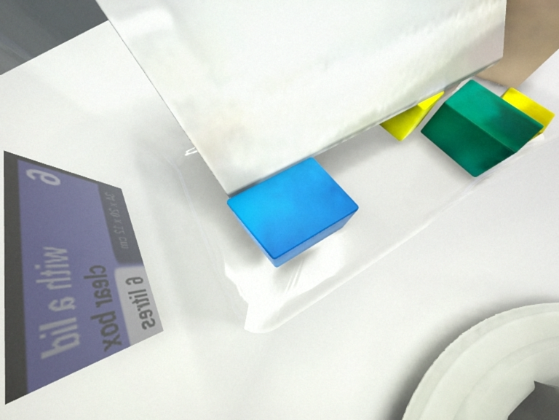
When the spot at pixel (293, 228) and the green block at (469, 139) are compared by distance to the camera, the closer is the spot at pixel (293, 228).
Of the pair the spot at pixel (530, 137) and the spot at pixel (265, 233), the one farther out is the spot at pixel (530, 137).
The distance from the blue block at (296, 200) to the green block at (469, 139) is 13.5 cm.
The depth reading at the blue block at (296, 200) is 9.8 cm.
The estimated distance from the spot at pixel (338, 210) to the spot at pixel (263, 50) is 8.6 cm.
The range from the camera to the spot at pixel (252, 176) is 10.0 cm.
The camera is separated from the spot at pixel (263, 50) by 8.8 cm.
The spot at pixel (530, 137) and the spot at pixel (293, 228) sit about 16.4 cm from each other.
